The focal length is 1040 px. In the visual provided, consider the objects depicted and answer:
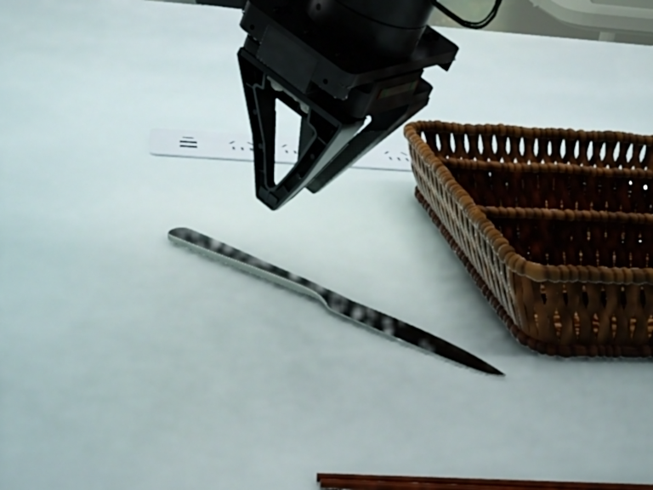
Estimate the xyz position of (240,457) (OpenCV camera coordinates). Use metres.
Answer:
(-0.034, 0.084, 0.412)

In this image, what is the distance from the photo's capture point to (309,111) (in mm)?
474

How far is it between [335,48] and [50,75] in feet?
1.622

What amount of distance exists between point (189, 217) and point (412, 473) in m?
0.270

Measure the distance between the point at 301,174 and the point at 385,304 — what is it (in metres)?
0.091

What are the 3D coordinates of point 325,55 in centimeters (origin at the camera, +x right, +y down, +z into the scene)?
(-0.1, -8.2, 44.8)

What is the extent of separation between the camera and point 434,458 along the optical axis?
42.7 centimetres

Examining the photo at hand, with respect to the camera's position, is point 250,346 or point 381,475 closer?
point 381,475

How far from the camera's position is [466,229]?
1.912 feet

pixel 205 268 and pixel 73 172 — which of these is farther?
pixel 73 172

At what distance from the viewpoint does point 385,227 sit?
655 millimetres

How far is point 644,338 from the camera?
0.525 metres

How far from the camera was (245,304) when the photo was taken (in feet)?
1.756

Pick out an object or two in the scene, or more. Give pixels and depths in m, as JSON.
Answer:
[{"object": "brown wicker cutlery tray", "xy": [473, 233], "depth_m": 0.571}, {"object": "silver table knife", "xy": [406, 336], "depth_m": 0.517}, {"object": "chopstick", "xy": [431, 480], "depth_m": 0.406}]

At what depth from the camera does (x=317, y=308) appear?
21.27 inches

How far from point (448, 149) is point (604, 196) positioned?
0.113m

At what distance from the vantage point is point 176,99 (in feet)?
2.839

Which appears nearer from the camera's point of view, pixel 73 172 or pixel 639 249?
pixel 639 249
